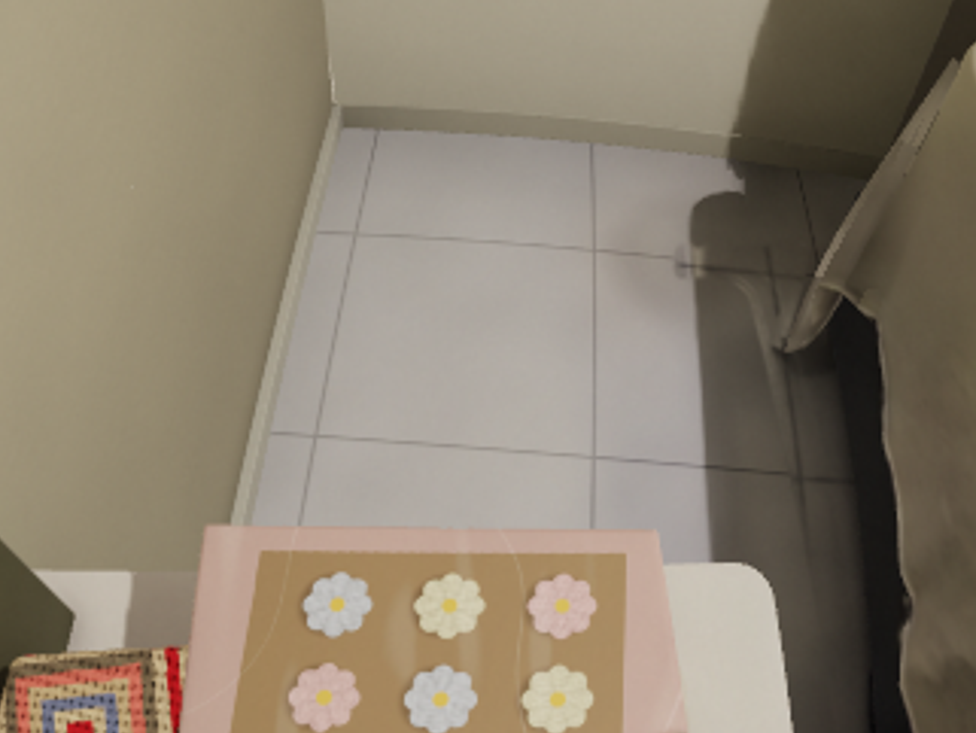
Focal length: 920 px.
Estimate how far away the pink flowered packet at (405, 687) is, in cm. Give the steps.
True size ≈ 25.4 cm
Opposite edges: (183, 687), (681, 687)
Apparent size = 681 - 183 = 498 px
Depth = focal length · true size / apparent size = 920 · 25.4 / 498 = 46.9 cm
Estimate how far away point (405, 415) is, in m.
1.551
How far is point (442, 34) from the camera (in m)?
1.664
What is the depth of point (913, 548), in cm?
109.7
